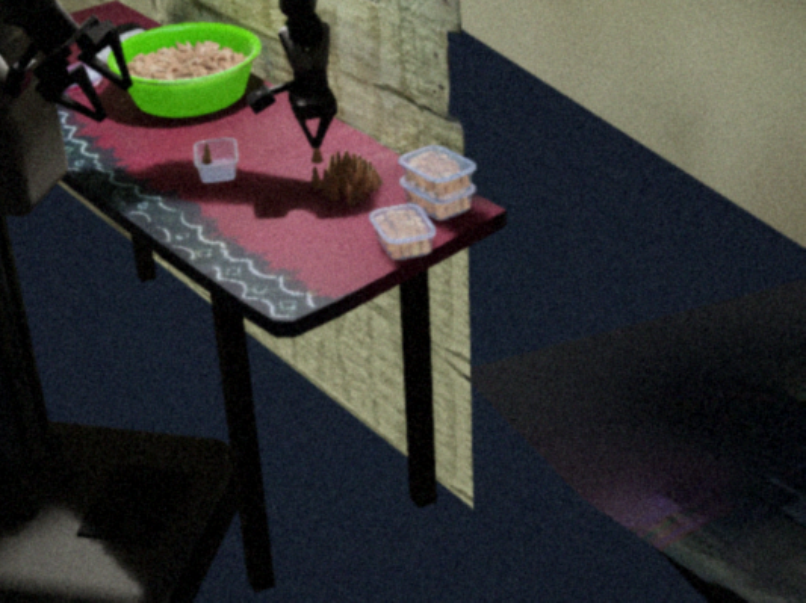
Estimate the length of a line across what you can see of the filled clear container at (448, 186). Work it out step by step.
True size ~ 10.8 cm
Edges: (405, 182), (469, 186)
Apparent size = sqrt((469 - 405)**2 + (186 - 182)**2) = 64 px
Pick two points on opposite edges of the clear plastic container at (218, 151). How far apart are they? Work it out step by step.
True size ~ 8.2 cm
Edges: (193, 163), (238, 158)
Apparent size = sqrt((238 - 193)**2 + (163 - 158)**2) = 45 px
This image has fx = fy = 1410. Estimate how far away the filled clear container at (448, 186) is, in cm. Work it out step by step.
Depth = focal length * true size / apparent size = 1410 * 10.8 / 64 = 237.9 cm
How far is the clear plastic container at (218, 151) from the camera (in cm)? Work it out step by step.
Depth = focal length * true size / apparent size = 1410 * 8.2 / 45 = 256.9 cm
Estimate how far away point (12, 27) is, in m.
1.985
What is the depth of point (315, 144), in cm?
240.8
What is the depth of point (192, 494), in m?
2.537
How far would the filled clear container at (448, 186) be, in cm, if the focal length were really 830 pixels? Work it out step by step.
Depth = focal length * true size / apparent size = 830 * 10.8 / 64 = 140.1 cm
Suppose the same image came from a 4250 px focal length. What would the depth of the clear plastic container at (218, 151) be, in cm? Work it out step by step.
Depth = focal length * true size / apparent size = 4250 * 8.2 / 45 = 774.4 cm
